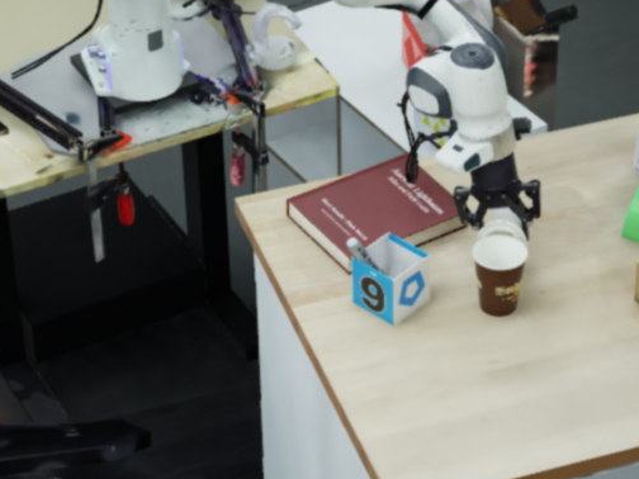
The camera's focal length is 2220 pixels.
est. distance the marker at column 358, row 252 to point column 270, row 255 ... 0.2 m
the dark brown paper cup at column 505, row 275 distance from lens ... 3.5 m
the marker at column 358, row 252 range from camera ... 3.5 m
